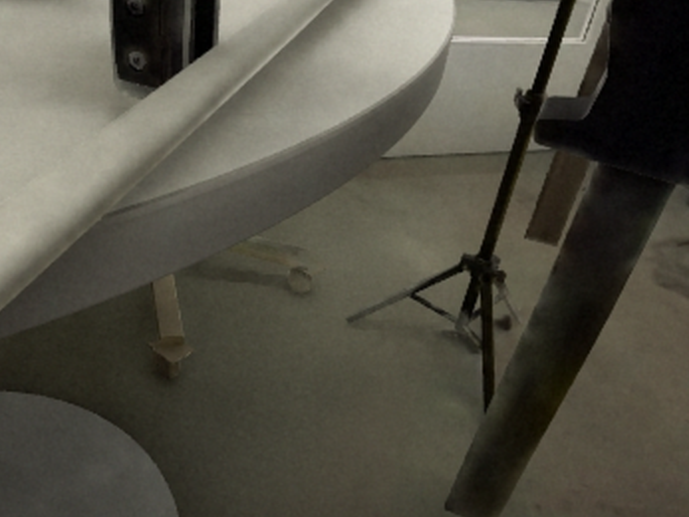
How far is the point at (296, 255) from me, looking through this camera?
roughly 1339 mm
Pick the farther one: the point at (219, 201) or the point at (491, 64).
the point at (491, 64)
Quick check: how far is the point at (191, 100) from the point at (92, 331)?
roughly 1134 mm
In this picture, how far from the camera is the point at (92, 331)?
roughly 1216 mm
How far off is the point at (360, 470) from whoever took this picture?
roughly 1054 mm
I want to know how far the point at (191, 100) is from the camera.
roughly 171 mm
